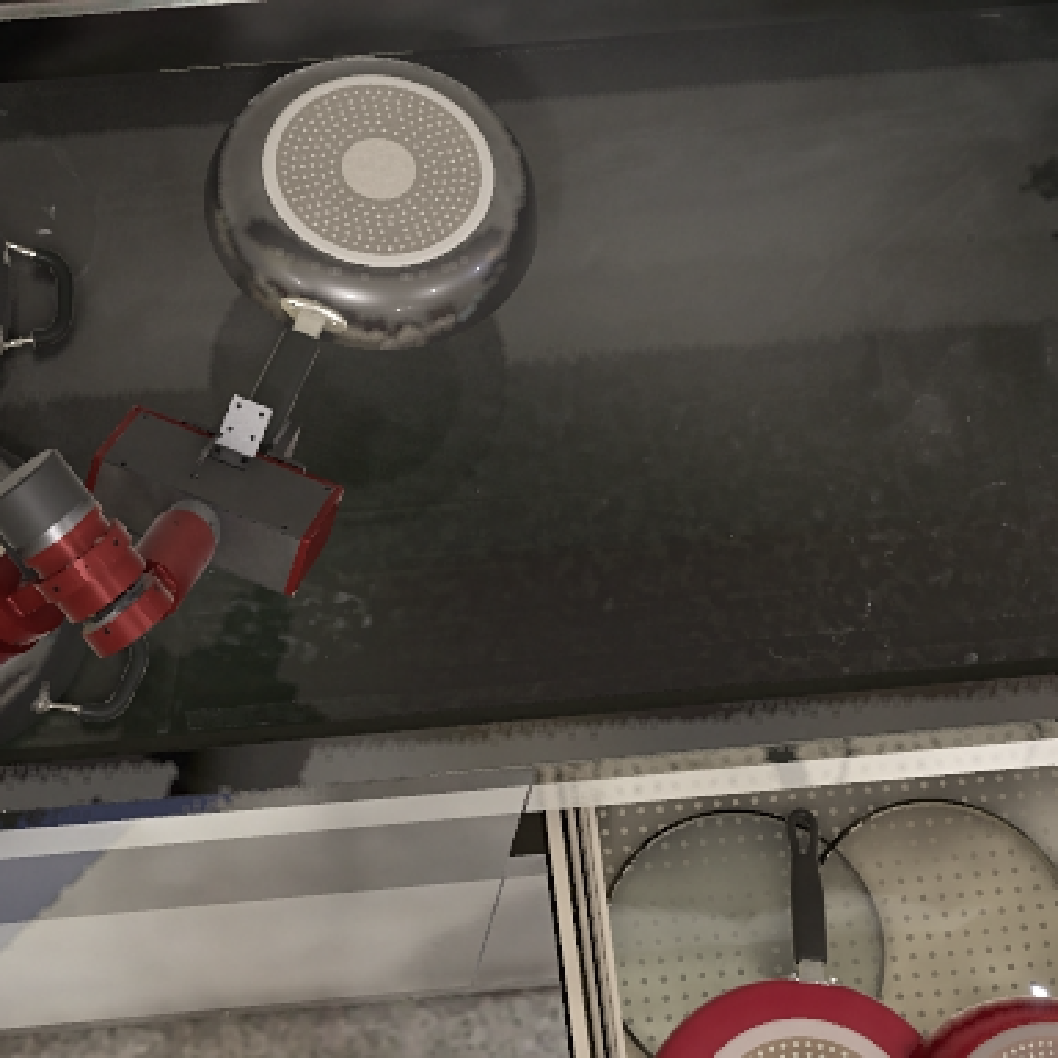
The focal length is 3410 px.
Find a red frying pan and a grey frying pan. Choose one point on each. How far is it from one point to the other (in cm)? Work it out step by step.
Red frying pan: pixel (825, 1012), depth ~ 266.8 cm
Grey frying pan: pixel (417, 249), depth ~ 233.1 cm
Offset across the image ~ 65.7 cm
Depth offset = 266.8 - 233.1 = 33.7 cm
Total distance = sqrt(offset across the image**2 + depth offset**2) = sqrt(65.7**2 + 33.7**2) = 73.8 cm
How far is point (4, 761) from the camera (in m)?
2.428
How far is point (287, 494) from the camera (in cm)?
219.5
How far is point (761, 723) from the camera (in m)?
2.437
